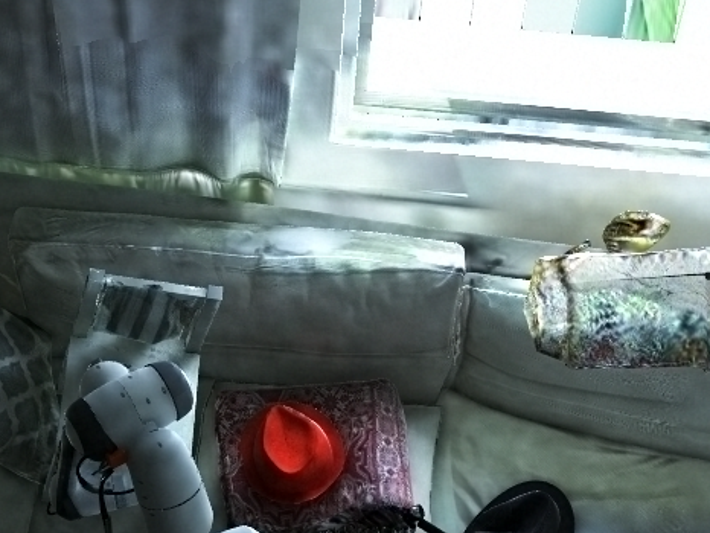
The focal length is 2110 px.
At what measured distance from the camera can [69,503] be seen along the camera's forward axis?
12.446ft

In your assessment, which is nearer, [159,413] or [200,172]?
[159,413]

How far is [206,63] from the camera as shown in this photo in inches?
166.04

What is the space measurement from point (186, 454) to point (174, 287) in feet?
2.512

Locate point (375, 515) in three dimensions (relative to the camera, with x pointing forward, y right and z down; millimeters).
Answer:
(4319, 42, 507)

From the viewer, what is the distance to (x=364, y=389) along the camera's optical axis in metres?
4.505

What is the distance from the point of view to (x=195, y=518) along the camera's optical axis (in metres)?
3.470

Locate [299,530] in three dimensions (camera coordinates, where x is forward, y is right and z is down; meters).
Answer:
(4.361, -0.114, 0.544)

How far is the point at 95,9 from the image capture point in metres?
4.097

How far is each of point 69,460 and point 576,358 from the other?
115.2 cm

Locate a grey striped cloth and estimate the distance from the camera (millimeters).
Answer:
(140, 315), 4188 millimeters

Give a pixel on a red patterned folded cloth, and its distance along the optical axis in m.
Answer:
(381, 450), 4.381 m

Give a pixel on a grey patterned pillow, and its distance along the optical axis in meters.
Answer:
[0,367], 4.373 meters

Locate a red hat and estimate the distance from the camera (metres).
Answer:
[281, 453], 4.340 metres

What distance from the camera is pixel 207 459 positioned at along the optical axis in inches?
175.25

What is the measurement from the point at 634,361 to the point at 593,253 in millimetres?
246

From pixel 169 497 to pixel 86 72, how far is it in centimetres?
114.5

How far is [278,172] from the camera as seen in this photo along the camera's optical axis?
4.551 metres

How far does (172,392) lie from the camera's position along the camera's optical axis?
347.2 centimetres

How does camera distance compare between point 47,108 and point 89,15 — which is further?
point 47,108

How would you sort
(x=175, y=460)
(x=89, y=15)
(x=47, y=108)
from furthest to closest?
(x=47, y=108) → (x=89, y=15) → (x=175, y=460)
